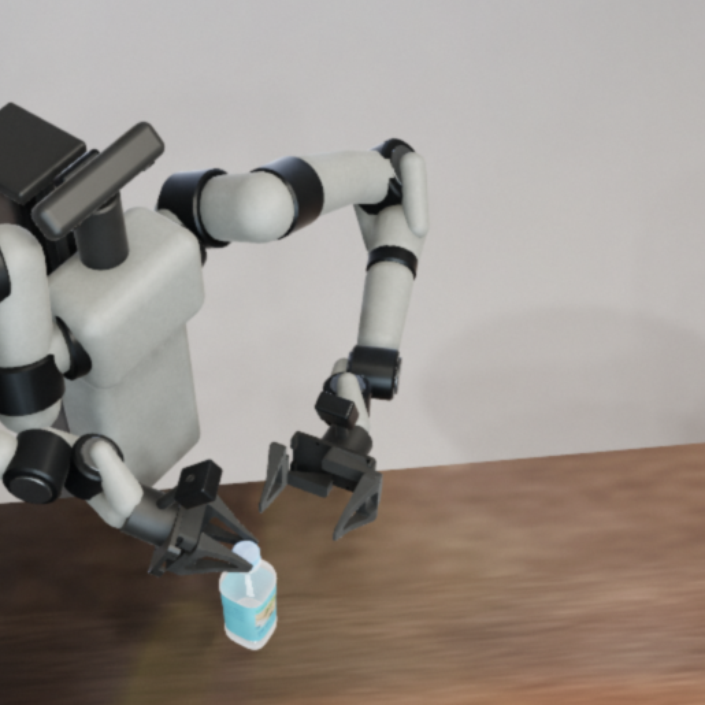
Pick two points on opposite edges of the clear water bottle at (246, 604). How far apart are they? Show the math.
True size ≈ 6.3 cm
Opposite edges: (223, 604), (276, 604)
Apparent size = 276 - 223 = 53 px
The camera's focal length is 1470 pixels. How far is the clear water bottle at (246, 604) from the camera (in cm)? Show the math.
Depth = focal length * true size / apparent size = 1470 * 6.3 / 53 = 174.7 cm
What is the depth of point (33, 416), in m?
1.700
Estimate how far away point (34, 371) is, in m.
1.661
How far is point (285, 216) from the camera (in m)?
1.703
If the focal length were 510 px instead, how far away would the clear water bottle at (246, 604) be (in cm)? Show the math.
Depth = focal length * true size / apparent size = 510 * 6.3 / 53 = 60.6 cm
